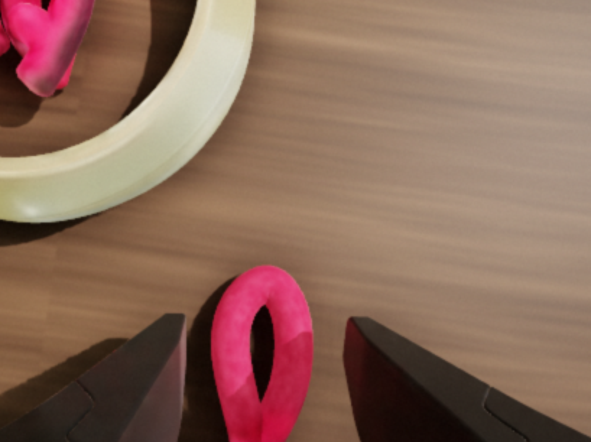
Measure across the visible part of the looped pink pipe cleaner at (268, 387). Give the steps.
Physical size: about 1.9 cm
Edge pixels: (216, 387), (307, 387)
Size in pixels = 307 - 216 = 91 px
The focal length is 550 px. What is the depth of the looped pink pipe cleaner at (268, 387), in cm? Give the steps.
Distance from the camera = focal length * physical size / size in pixels = 550 * 1.9 / 91 = 11.5 cm
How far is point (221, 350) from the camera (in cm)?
11.4
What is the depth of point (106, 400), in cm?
6.9
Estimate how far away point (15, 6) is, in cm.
11.3
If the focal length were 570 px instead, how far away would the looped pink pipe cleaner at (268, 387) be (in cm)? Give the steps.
Distance from the camera = focal length * physical size / size in pixels = 570 * 1.9 / 91 = 11.9 cm
